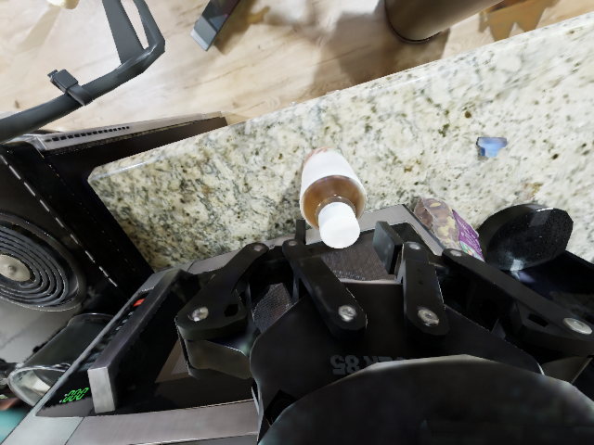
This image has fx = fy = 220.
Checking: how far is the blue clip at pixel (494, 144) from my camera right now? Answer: 13 inches
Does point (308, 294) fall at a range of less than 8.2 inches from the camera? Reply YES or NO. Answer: YES
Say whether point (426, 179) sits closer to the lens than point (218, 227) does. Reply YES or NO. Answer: YES
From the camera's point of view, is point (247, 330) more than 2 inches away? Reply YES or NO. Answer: YES
